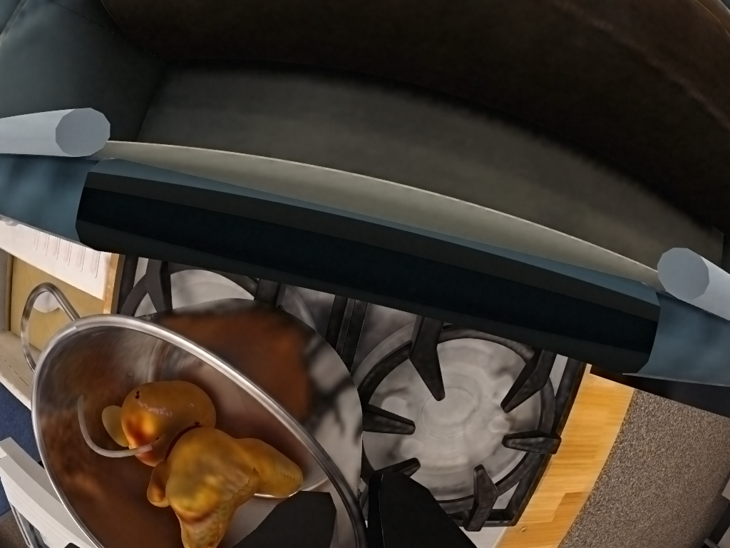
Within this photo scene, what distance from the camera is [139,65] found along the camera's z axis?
0.205ft

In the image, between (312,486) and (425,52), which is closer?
(425,52)

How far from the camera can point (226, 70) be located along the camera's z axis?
0.07m

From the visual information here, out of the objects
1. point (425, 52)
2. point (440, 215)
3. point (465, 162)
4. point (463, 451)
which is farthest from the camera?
point (463, 451)

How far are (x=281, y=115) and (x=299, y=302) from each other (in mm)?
105

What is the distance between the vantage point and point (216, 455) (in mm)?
80

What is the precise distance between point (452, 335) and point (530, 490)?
0.12 m

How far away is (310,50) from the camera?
0.06 m

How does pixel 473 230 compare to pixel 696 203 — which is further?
pixel 696 203

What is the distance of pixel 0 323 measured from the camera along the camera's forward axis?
0.837ft

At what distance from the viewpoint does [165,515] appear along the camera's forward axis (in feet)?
0.26

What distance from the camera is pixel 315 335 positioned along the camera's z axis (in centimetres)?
10.2

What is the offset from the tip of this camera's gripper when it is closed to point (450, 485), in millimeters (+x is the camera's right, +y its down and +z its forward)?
(55, 75, 102)

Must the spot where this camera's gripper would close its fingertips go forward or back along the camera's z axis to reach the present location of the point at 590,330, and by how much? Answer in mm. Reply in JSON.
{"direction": "back", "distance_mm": 41}

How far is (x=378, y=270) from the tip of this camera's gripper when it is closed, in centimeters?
6.9

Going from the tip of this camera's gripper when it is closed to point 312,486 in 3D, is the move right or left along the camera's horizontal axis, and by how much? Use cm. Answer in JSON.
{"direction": "left", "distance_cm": 1.9}

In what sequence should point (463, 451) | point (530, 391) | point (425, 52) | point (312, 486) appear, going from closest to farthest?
point (425, 52)
point (312, 486)
point (530, 391)
point (463, 451)

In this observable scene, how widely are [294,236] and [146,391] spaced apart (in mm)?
100

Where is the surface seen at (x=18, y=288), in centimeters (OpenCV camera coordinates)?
(-48.4, 2.0, 27.2)

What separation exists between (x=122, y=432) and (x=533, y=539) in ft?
0.93

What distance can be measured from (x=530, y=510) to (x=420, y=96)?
0.26m

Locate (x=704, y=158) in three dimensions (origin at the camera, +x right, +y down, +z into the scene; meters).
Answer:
(0.073, -0.025, 0.040)

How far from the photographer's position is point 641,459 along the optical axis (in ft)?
2.32

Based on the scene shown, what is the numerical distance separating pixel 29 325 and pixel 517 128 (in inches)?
21.65

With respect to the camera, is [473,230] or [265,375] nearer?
[473,230]

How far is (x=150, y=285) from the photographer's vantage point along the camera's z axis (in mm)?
142

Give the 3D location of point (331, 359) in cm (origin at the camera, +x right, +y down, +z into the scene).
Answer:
(-1.0, 2.6, 9.6)
